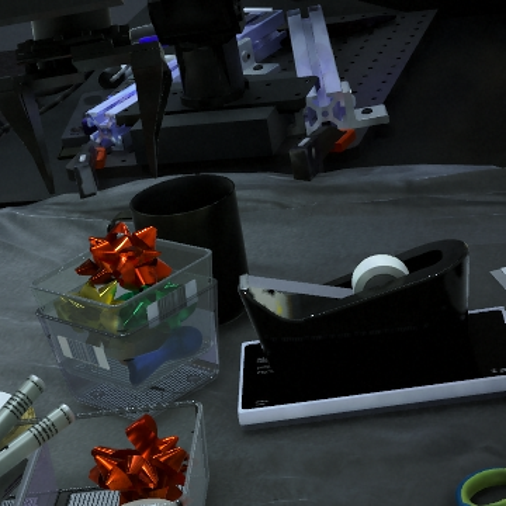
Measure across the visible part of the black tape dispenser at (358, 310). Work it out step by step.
Physical size ~ 14.7 cm
Endpoints: (254, 328), (467, 292)
Size in pixels = sqrt((467 - 254)**2 + (328 - 292)**2) = 216 px
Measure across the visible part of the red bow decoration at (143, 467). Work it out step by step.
Physical size ~ 5.0 cm
Endpoints: (111, 490), (175, 446)
Size in pixels = sqrt((175 - 111)**2 + (490 - 446)**2) = 78 px
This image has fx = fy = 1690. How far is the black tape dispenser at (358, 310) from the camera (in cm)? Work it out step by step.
Depth = focal length * physical size / size in pixels = 1690 * 14.7 / 216 = 115.0 cm
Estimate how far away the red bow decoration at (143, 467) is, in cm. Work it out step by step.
Depth = focal length * physical size / size in pixels = 1690 * 5.0 / 78 = 108.3 cm
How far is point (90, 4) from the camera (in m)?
1.115
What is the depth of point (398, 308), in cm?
115.9
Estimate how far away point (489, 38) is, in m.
1.857
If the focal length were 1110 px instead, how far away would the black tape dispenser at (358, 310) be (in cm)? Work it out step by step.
Depth = focal length * physical size / size in pixels = 1110 * 14.7 / 216 = 75.5 cm
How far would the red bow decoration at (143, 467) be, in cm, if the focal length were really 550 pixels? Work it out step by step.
Depth = focal length * physical size / size in pixels = 550 * 5.0 / 78 = 35.3 cm
